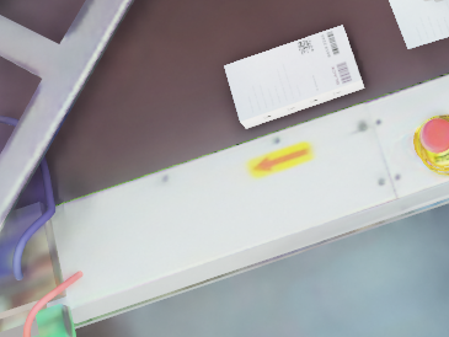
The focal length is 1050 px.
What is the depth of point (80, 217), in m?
1.329
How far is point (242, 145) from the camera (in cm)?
133.6
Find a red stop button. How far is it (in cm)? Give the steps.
Position in the image: (436, 134)
Edge pixels: (437, 118), (437, 153)
Apparent size = 153 − 118 = 35 px
Actual size ≈ 4.4 cm
Depth = focal length × actual size ÷ apparent size = 1050 × 4.4 ÷ 35 = 132.0 cm
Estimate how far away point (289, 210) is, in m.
1.301
